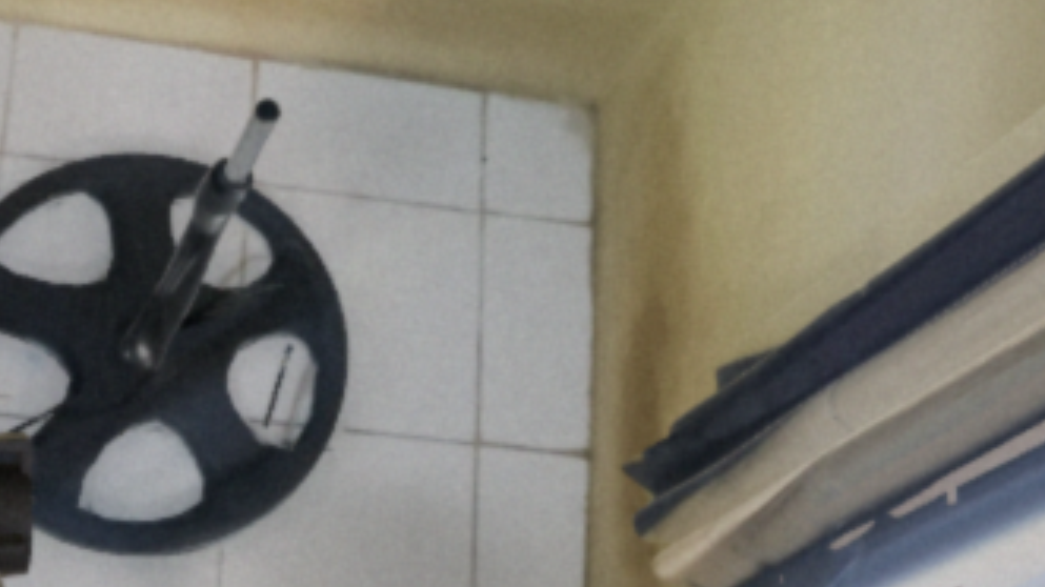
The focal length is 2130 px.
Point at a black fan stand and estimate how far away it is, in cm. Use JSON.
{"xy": [143, 317], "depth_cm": 230.0}
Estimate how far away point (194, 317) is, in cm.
249.0
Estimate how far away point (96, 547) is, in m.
2.351
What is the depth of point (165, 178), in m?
2.562
